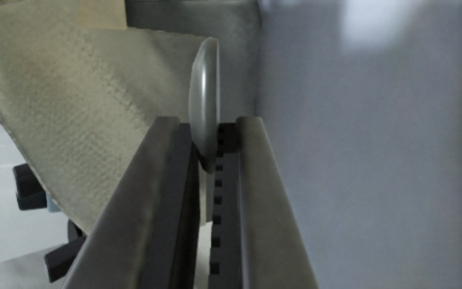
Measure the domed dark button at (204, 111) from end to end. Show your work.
Physical span ≈ 2.0 cm
Edges: (204, 40), (204, 170)
Apparent span = 170 - 40 = 130 px
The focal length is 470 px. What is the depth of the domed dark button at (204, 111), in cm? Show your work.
Distance = focal length × physical span / apparent span = 470 × 2.0 / 130 = 7.2 cm
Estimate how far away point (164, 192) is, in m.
0.06
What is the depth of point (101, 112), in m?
0.17
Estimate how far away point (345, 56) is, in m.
0.16
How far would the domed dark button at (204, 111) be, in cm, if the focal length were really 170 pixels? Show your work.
Distance = focal length × physical span / apparent span = 170 × 2.0 / 130 = 2.6 cm
